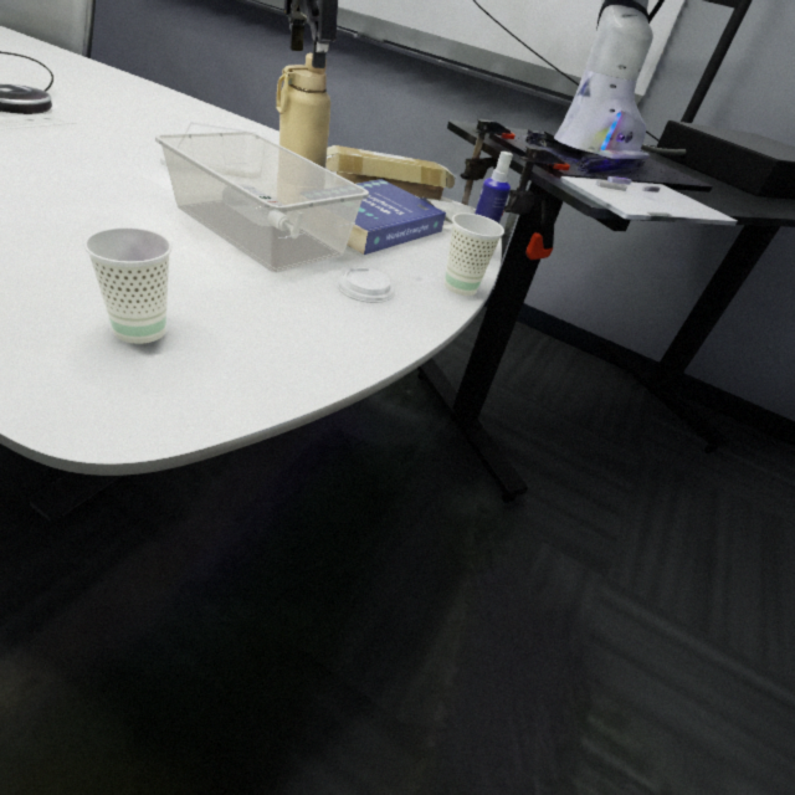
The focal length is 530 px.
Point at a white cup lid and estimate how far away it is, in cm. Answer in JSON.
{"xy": [370, 285], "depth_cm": 83.0}
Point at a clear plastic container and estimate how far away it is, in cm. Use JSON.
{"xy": [268, 242], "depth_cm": 80.4}
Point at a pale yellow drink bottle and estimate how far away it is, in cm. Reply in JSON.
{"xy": [302, 137], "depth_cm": 95.9}
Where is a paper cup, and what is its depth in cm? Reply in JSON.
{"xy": [124, 292], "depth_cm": 58.7}
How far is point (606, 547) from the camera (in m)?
1.490
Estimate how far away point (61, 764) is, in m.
0.890
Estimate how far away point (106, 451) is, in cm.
50.7
